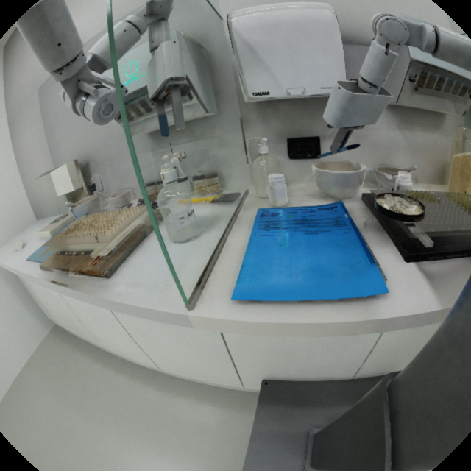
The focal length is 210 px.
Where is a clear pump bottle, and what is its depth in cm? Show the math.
Pixel: (261, 172)
Edges: (252, 169), (277, 164)
Size in pixels = sqrt((277 - 252)^2 + (169 - 164)^2) = 25 px
Physical size ≈ 7.7 cm
Distance = focal length * physical size / size in pixels = 210 * 7.7 / 25 = 64.7 cm
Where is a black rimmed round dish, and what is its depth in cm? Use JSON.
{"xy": [392, 213], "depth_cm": 30.9}
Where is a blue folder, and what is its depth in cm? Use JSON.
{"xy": [274, 266], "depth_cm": 33.7}
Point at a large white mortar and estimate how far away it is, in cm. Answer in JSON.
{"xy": [350, 183], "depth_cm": 49.9}
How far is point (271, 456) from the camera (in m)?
0.409
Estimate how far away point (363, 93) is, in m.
0.270
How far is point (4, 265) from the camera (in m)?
0.601
